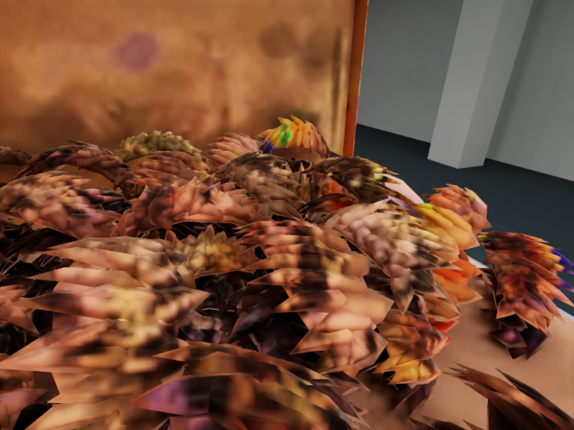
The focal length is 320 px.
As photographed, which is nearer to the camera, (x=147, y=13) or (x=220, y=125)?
(x=147, y=13)

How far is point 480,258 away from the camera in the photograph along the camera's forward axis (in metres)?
1.716

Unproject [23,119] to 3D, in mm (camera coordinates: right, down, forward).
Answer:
(-163, -60, 200)

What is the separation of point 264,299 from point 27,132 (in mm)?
201

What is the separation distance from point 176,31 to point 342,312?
0.725 ft

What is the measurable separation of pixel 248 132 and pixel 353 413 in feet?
0.734

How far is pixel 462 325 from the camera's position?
168 mm

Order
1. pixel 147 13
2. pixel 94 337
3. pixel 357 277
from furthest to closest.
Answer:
pixel 147 13
pixel 357 277
pixel 94 337

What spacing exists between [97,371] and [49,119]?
20.7 centimetres

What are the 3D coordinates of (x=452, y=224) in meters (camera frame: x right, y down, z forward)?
(0.067, 0.004, 0.131)

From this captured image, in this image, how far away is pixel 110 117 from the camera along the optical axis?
221 mm

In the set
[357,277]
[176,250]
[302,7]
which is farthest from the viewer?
[302,7]

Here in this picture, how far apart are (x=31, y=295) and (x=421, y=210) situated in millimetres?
181

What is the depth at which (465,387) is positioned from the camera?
5.29 inches

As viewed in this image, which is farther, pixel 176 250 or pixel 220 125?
pixel 220 125

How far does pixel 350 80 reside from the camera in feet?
0.951

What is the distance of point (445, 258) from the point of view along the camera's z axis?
126 mm

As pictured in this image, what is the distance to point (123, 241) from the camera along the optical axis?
0.287 ft

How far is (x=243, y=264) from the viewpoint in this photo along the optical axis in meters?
0.140

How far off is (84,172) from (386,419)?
23.4 cm

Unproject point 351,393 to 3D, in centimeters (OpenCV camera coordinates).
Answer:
(2.6, 7.2, 12.9)

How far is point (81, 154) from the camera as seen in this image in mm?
160

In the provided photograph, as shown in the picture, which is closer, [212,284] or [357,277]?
[357,277]
